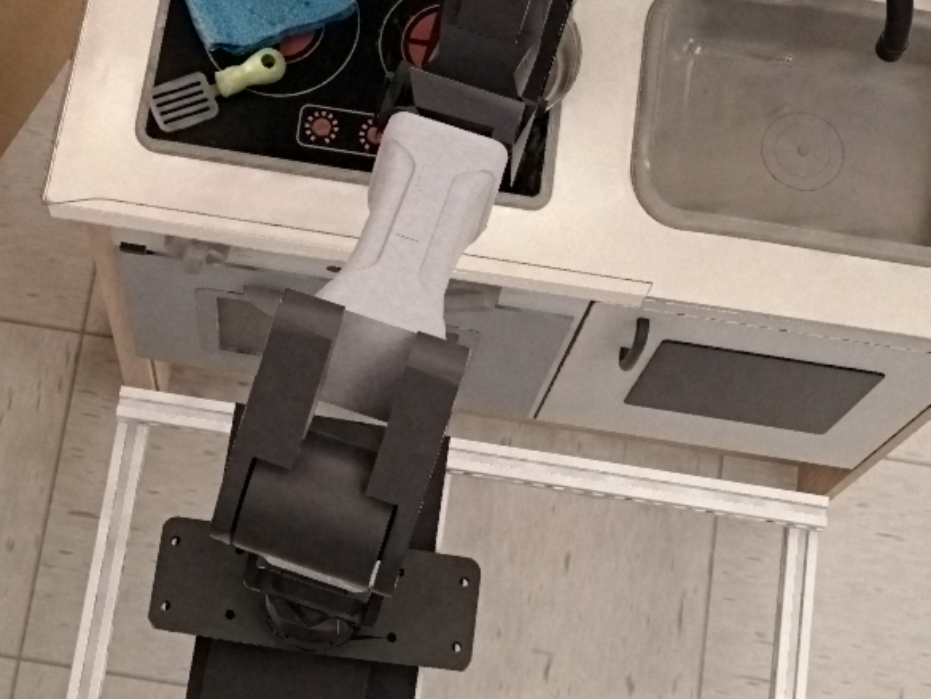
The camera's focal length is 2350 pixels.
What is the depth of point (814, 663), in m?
2.13
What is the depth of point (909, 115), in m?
1.66
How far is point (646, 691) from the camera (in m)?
2.12
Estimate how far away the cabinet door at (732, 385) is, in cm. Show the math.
Real span ≈ 26.5 cm
Edge pixels: (565, 360), (916, 414)
Span in the image = √((916 - 565)² + (414 - 360)²) = 355 px
Distance = focal length × real span / span in the image = 2350 × 26.5 / 355 = 175.4 cm
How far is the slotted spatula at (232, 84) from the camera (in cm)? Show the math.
Real span ≈ 9.3 cm
Edge pixels: (153, 112), (284, 67)
Span in the image = √((284 - 153)² + (112 - 67)²) = 139 px
Distance = focal length × real span / span in the image = 2350 × 9.3 / 139 = 157.2 cm
